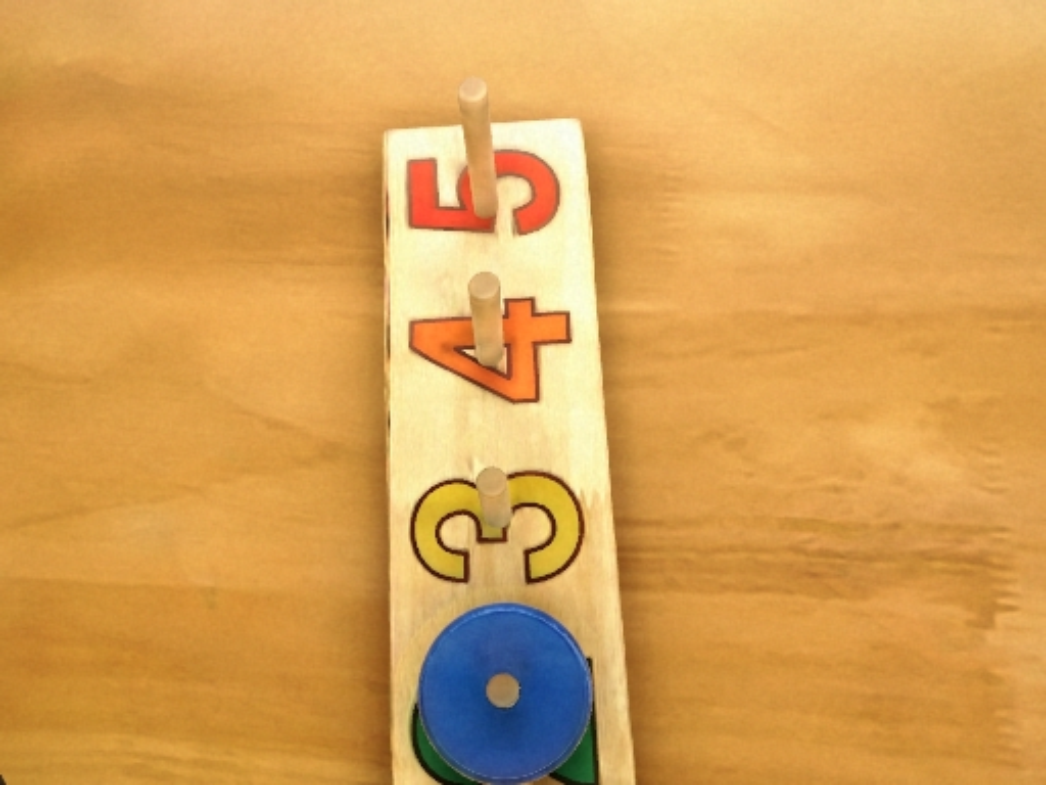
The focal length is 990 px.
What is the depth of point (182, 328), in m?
0.269
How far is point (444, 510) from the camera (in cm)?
23.9
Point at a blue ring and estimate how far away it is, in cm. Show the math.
Pixel: (534, 657)
Edges: (416, 694), (591, 694)
Size in pixels = 591 - 416 = 175 px
Physical size ≈ 3.8 cm
Distance = focal length · physical size / size in pixels = 990 · 3.8 / 175 = 21.5 cm
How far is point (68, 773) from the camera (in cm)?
23.5
